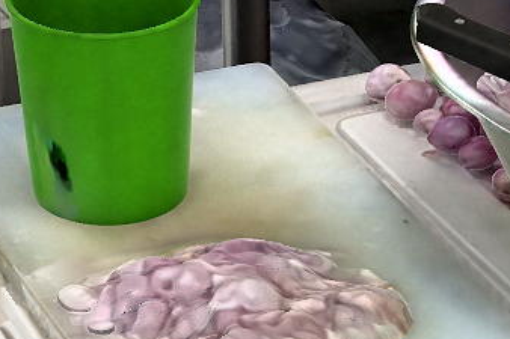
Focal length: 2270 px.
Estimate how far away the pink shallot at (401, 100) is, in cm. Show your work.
Actual size ≈ 3.0 cm
Edges: (384, 100), (435, 100)
Apparent size = 435 - 384 = 51 px
Depth = focal length * actual size / apparent size = 2270 * 3.0 / 51 = 133.5 cm
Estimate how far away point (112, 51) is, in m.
1.12
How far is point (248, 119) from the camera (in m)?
1.29
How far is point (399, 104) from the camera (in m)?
1.31
